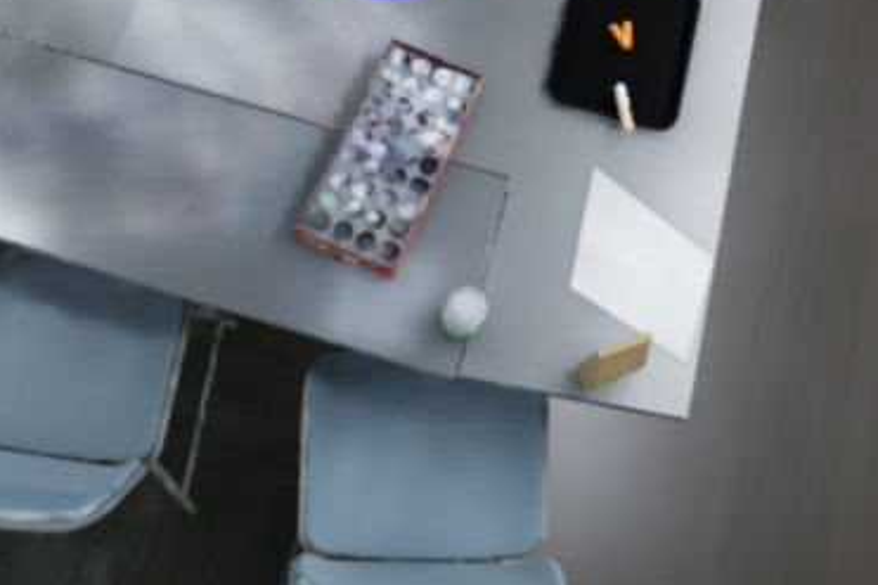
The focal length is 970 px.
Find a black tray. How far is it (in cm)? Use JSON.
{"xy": [625, 55], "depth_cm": 188.6}
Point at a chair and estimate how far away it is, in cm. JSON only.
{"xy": [69, 375], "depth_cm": 196.2}
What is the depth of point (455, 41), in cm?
186.8
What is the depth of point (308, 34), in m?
1.846
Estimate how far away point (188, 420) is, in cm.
253.6
